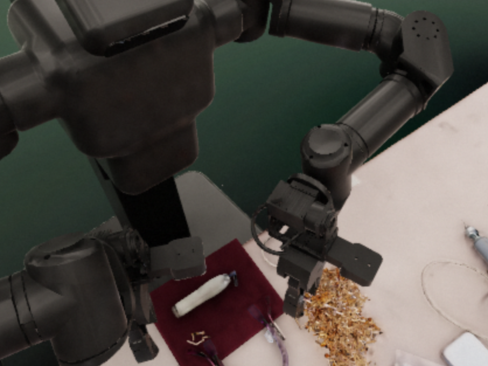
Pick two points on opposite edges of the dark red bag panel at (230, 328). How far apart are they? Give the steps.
Physical span ~ 22.0 cm
Edge pixels: (177, 362), (280, 297)
Apparent span = sqrt((280 - 177)**2 + (362 - 297)**2) = 122 px
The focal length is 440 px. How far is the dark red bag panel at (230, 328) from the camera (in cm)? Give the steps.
Distance from the camera = focal length * physical span / apparent span = 440 * 22.0 / 122 = 79.3 cm
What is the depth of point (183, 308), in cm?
82.3
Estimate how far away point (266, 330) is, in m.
0.814
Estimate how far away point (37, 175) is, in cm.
208.7
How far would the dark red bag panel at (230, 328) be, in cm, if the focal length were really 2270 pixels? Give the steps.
Distance from the camera = focal length * physical span / apparent span = 2270 * 22.0 / 122 = 409.3 cm
